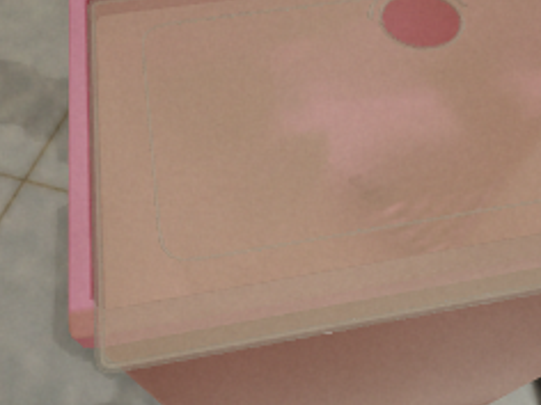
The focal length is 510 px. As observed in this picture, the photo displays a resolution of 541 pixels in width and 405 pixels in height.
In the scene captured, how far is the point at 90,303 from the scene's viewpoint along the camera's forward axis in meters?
0.110

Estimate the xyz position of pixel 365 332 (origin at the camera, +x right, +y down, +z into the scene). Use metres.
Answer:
(0.028, 0.039, 0.147)

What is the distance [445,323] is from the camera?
0.154 meters

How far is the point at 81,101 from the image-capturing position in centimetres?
14.1

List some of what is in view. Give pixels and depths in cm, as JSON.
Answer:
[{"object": "pink plastic box", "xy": [500, 225], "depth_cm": 11.7}]

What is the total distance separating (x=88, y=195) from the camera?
12.5cm

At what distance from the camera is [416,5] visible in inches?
7.63

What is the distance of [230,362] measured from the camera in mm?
148

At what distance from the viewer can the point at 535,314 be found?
0.164 meters

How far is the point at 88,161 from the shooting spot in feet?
0.429

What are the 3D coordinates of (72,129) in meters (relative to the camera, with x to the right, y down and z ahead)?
(-0.051, -0.018, 0.136)
